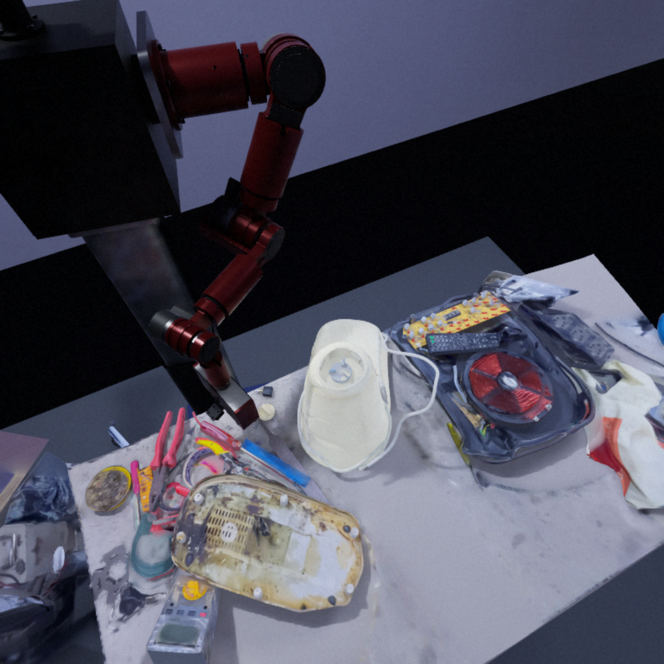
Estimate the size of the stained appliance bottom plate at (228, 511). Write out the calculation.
Physical size ≈ 37.1 cm
Edge pixels: (179, 512), (361, 573)
Apparent size = √((361 - 179)² + (573 - 512)²) = 192 px
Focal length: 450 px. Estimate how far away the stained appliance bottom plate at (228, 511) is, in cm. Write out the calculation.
Depth = focal length · physical size / apparent size = 450 · 37.1 / 192 = 87.0 cm
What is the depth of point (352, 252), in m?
2.705
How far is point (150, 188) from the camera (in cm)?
85.0
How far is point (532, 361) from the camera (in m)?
1.064
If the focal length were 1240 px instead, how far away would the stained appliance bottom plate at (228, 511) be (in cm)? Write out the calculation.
Depth = focal length · physical size / apparent size = 1240 · 37.1 / 192 = 239.6 cm
